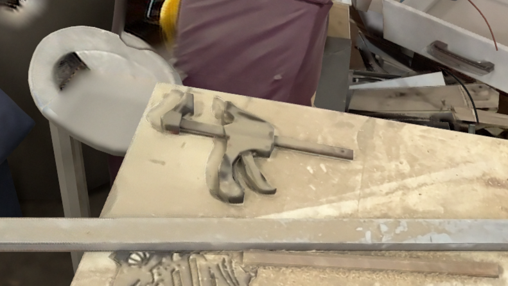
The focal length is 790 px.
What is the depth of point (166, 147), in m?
1.30
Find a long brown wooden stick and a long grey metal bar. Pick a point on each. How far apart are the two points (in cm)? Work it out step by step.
Long brown wooden stick: at (384, 263), depth: about 117.1 cm
Long grey metal bar: at (103, 231), depth: about 115.3 cm
Difference in the image plane: about 41.2 cm
Depth difference = 117.1 - 115.3 = 1.8 cm
Total distance = sqrt(difference in the image plane^2 + depth difference^2) = sqrt(41.2^2 + 1.8^2) = 41.2 cm
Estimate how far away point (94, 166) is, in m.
2.28
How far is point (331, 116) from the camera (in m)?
1.38
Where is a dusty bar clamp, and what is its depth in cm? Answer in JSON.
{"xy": [240, 143], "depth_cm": 129.3}
